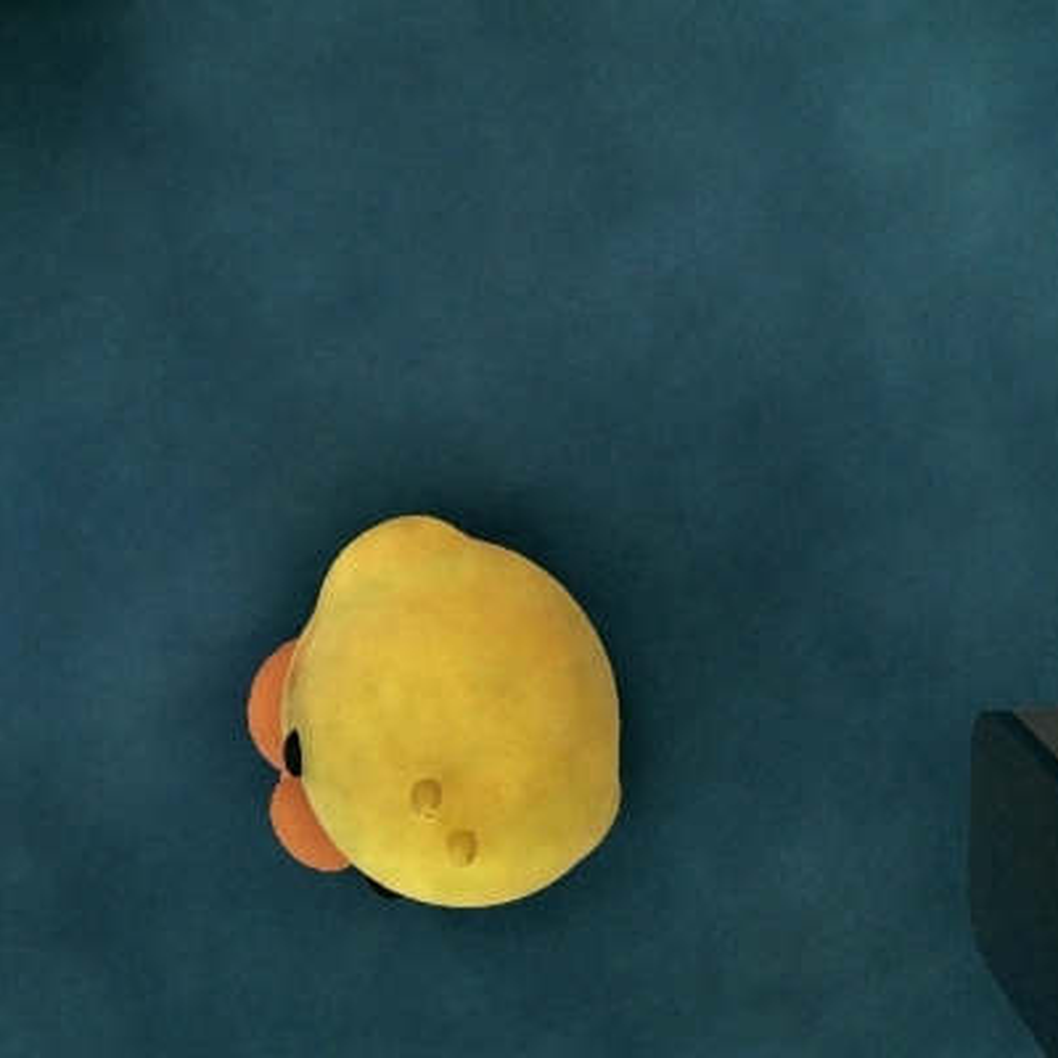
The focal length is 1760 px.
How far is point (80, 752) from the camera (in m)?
0.17
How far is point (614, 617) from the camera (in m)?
0.17
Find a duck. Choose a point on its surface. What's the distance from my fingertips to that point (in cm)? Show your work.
Where the fingertips would meet: pixel (449, 823), depth ≈ 15.1 cm
Duck: pixel (421, 778), depth ≈ 14.4 cm
Forward = object depth - fingertip depth = 14.4 - 15.1 = -0.7 cm
Right of the fingertips ≈ -0.2 cm
Down from the fingertips ≈ -0.5 cm
Total distance = √(forward² + right² + down²) = √((-0.7)² + (-0.2)² + (-0.5)²) = 0.9 cm
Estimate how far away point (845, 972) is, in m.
0.18
